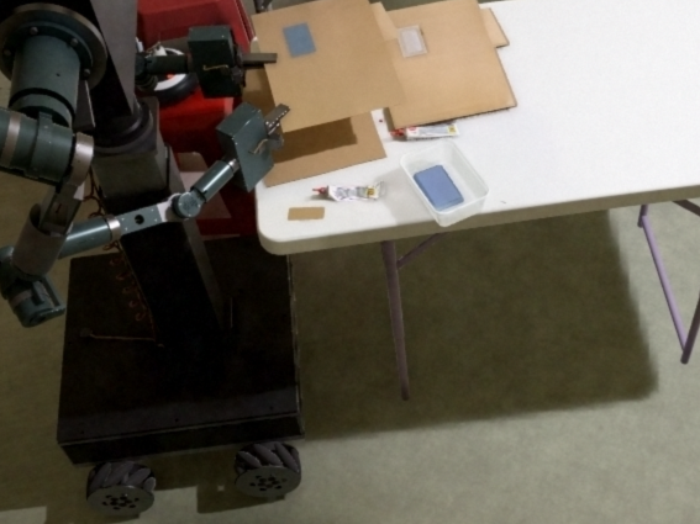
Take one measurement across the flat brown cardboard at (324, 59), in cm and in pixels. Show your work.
Real span ≈ 25.1 cm
Endpoints: (266, 74), (386, 44)
Span in the image = sqrt((386 - 266)^2 + (74 - 44)^2) = 124 px
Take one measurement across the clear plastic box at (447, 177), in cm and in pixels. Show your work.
Real span ≈ 12.1 cm
Endpoints: (420, 198), (471, 161)
Span in the image = sqrt((471 - 420)^2 + (198 - 161)^2) = 63 px
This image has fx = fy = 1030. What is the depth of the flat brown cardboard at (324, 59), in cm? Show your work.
Depth = focal length * real span / span in the image = 1030 * 25.1 / 124 = 208.5 cm
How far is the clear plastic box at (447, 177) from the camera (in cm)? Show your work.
Depth = focal length * real span / span in the image = 1030 * 12.1 / 63 = 197.8 cm
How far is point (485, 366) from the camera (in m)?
2.69
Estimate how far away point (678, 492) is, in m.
2.45
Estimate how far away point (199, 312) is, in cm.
233.7
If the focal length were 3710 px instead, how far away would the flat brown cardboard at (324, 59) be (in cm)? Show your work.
Depth = focal length * real span / span in the image = 3710 * 25.1 / 124 = 751.0 cm
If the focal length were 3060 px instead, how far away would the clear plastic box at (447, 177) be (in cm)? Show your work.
Depth = focal length * real span / span in the image = 3060 * 12.1 / 63 = 587.7 cm
